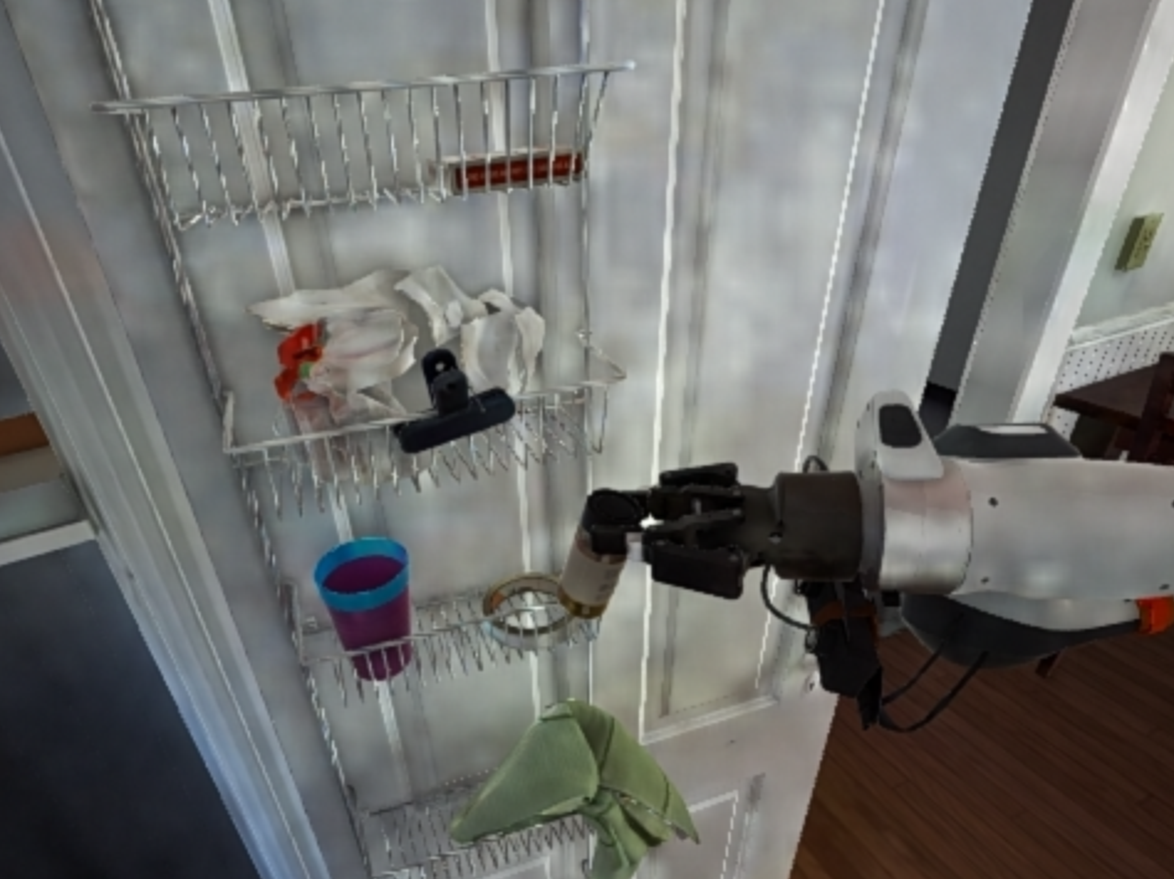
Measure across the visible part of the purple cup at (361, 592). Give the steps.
Real size ≈ 6.9 cm
Edges: (324, 602), (408, 581)
Size in the image = √((408 − 324)² + (602 − 581)²) = 87 px
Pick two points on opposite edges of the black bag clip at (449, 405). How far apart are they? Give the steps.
Real size ≈ 6.2 cm
Edges: (430, 351), (461, 438)
Size in the image = √((461 − 430)² + (438 − 351)²) = 92 px
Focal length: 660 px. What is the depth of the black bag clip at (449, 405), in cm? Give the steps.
Depth = focal length × real size / size in the image = 660 × 6.2 / 92 = 44.5 cm
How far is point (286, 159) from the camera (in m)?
0.46
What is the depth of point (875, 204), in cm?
60.8
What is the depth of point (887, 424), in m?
0.42
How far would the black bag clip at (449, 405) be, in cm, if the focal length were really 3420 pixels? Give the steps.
Depth = focal length × real size / size in the image = 3420 × 6.2 / 92 = 230.5 cm
